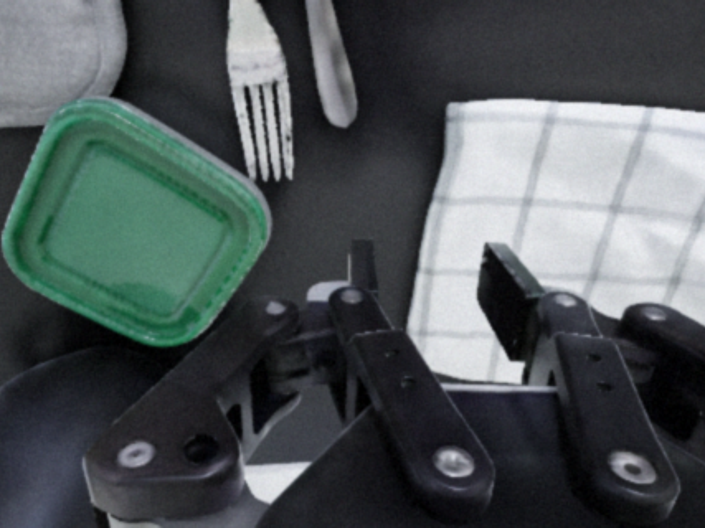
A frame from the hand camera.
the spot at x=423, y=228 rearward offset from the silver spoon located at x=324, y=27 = 4.6 centimetres
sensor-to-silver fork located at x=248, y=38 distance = 19.3 centimetres
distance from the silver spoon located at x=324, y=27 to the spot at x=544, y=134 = 9.8 centimetres
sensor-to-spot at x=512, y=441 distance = 8.6 centimetres
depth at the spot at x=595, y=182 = 22.1 centimetres
